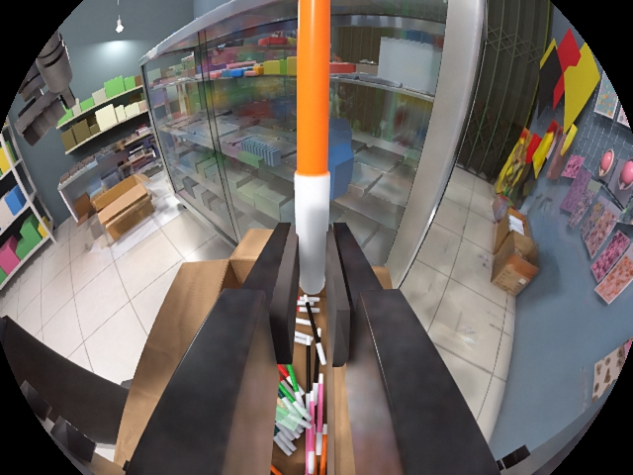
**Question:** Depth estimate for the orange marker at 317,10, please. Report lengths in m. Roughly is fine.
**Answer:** about 0.03 meters

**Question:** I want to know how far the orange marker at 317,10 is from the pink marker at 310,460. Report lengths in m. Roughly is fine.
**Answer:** about 0.43 meters

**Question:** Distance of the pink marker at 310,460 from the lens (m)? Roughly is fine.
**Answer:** about 0.23 meters

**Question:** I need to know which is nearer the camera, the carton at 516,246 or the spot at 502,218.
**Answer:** the carton at 516,246

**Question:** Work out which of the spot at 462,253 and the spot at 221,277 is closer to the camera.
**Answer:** the spot at 221,277

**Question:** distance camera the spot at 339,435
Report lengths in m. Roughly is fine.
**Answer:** about 0.19 meters

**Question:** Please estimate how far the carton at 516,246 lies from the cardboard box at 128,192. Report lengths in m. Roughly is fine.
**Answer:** about 2.55 meters

